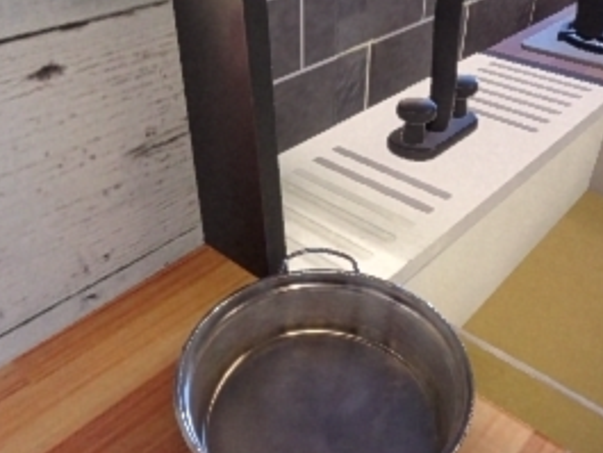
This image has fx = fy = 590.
The z-distance from the camera to the silver metal vessel seen at 265,383 is 8.8 inches.
The range from the camera to the spot at pixel 308,308 is 9.4 inches.
The front-to-back separation from the spot at pixel 478,445 back to the spot at pixel 253,342 is 1.3 inches.
Between the spot at pixel 58,363 and the spot at pixel 463,367, the one that comes first in depth is the spot at pixel 463,367.
Between the spot at pixel 342,169 and the spot at pixel 105,385, the one more in the foreground is the spot at pixel 105,385.
